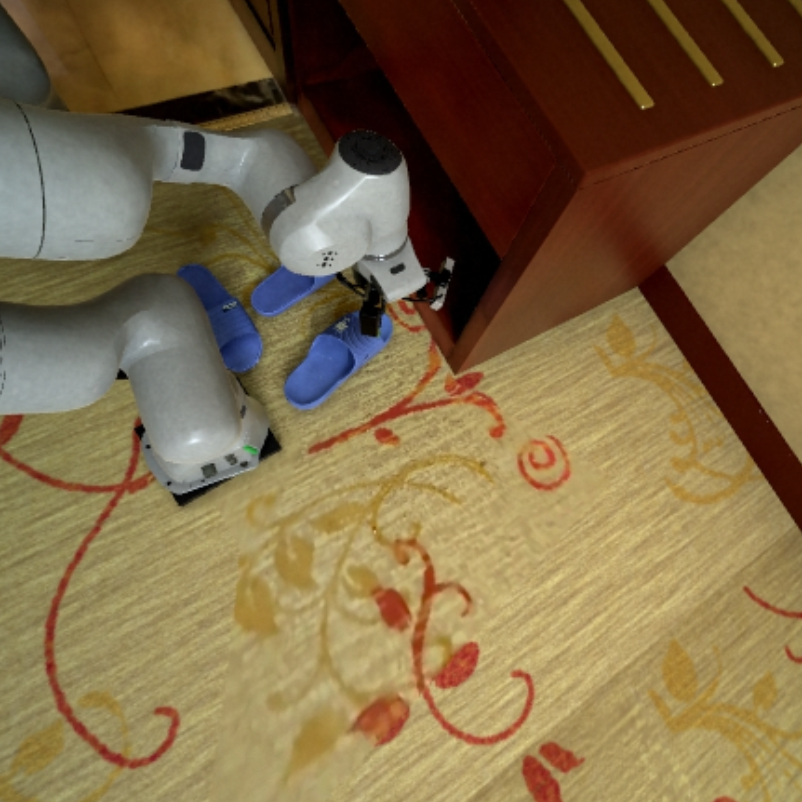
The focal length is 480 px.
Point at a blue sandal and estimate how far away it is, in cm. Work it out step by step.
Position in the image: (300, 391)
Edges: (318, 336), (351, 374)
Size in the image = sqrt((351 - 318)**2 + (374 - 336)**2) = 50 px
Physical size ~ 10.6 cm
Depth = focal length * physical size / size in the image = 480 * 10.6 / 50 = 101.8 cm
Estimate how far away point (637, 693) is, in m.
0.971
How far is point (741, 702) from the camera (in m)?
1.013
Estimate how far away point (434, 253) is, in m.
1.057
